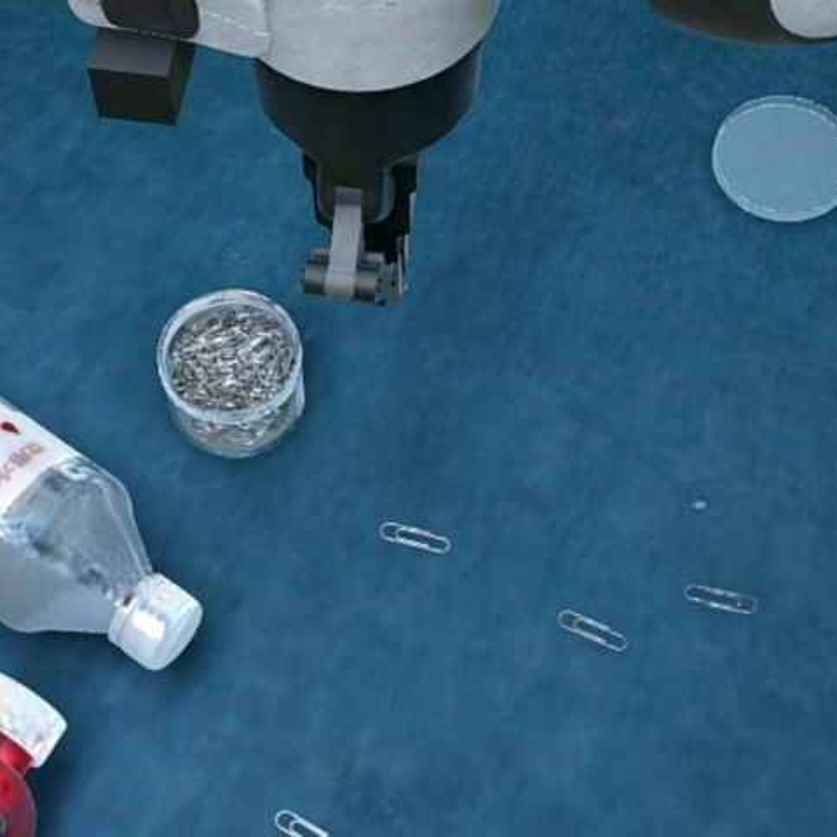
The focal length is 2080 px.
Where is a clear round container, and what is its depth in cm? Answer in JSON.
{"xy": [265, 415], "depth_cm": 83.0}
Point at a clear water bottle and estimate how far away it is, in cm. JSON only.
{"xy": [77, 523], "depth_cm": 77.4}
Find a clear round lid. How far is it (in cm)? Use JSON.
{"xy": [799, 154], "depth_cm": 91.3}
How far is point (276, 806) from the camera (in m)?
0.79
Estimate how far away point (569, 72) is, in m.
0.94
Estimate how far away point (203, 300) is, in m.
0.84
